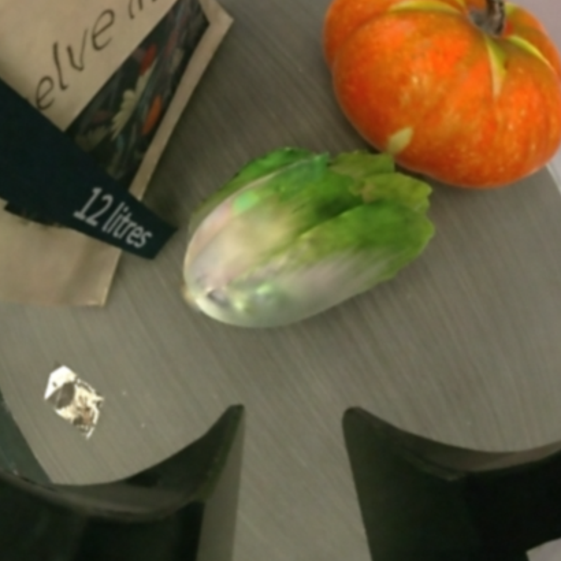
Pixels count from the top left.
[request] How far is the beige tote bag near column 104, row 3 from where the picture was taken?
[reply] ~6.6 centimetres
[request] Is the orange pumpkin near column 449, row 40 further away from the camera than the surface at column 400, row 275?
[reply] No
[request] Distance, the beige tote bag near column 104, row 3 to the orange pumpkin near column 449, row 40?
[reply] ~18.7 centimetres
[request] Find the distance between the green leafy vegetable near column 293, row 270 and the camera.
[reply] ~16.0 centimetres
[request] At what distance from the camera does the surface at column 288, row 431 appear?
[reply] ~24.7 centimetres
[request] Find the distance between the surface at column 245, row 12 and the camera.
[reply] ~25.9 centimetres
[request] Which lies at the greater depth: the surface at column 33, row 52 or the surface at column 396, row 370?
[reply] The surface at column 396, row 370
